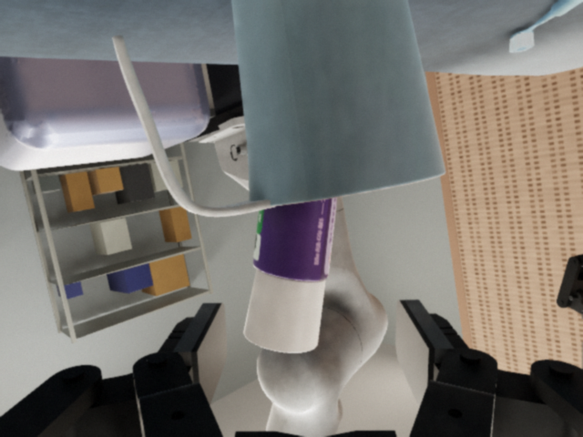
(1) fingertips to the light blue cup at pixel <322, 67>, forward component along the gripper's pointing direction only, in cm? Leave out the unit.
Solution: 1.1
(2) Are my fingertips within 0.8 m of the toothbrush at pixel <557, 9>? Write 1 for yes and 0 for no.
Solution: 1
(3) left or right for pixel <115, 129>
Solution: left
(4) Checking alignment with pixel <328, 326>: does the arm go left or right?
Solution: right
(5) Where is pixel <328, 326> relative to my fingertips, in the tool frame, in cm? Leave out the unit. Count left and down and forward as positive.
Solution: -3.2, 18.6, 39.6
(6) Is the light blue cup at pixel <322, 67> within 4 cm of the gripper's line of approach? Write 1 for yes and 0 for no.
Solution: 0
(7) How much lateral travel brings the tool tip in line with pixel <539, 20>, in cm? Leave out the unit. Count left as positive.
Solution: -18.9
